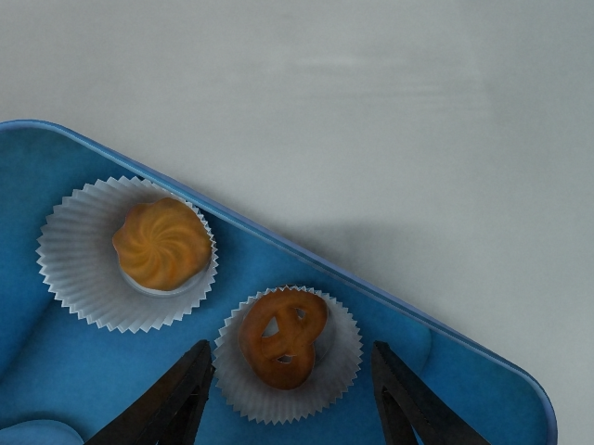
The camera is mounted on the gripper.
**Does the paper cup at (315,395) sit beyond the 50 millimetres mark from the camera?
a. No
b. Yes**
b

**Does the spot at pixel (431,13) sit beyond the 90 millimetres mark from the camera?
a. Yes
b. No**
a

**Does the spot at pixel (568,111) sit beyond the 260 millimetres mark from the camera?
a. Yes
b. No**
b

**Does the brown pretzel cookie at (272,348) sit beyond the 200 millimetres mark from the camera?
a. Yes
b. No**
b

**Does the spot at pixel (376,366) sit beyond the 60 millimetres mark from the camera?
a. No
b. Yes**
b

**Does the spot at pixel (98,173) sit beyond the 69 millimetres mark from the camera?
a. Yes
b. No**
a

